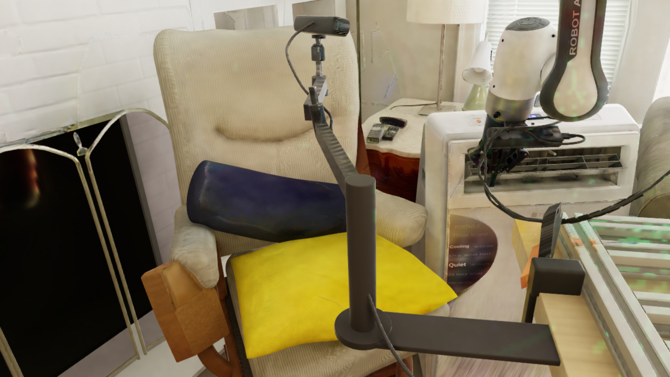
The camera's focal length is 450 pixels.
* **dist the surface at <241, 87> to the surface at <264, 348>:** 0.733 meters
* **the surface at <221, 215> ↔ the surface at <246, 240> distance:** 0.236 meters
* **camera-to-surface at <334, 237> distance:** 1.099 meters
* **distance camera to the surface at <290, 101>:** 1.312 meters
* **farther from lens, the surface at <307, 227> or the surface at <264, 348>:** the surface at <307, 227>
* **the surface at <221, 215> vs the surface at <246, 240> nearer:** the surface at <221, 215>
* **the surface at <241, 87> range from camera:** 1.257 meters
